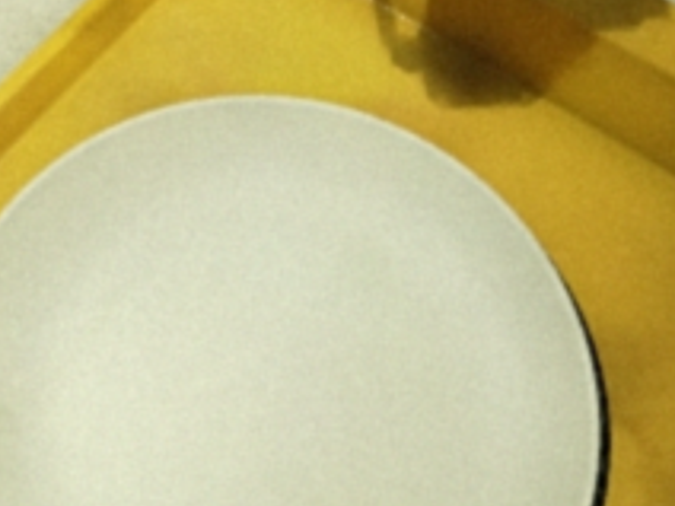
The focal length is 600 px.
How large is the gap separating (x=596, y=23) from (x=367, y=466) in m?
0.182

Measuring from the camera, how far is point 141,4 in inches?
10.34

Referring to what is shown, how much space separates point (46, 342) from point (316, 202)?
0.106 m

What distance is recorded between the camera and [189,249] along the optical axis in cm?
20.5

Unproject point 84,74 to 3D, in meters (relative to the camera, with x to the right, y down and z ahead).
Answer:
(-0.106, -0.072, 0.246)

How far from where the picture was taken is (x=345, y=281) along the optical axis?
21.3 centimetres

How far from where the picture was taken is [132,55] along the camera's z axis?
25.5 centimetres

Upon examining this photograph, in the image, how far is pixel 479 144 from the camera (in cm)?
26.7

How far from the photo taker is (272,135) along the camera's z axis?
22.3 cm

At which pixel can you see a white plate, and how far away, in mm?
(151, 504), 166 mm

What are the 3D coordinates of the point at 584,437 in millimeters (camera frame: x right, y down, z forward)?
(70, 57, 194)

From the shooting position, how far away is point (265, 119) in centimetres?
22.1

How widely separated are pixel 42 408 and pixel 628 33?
0.246 m

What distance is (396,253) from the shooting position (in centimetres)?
22.2
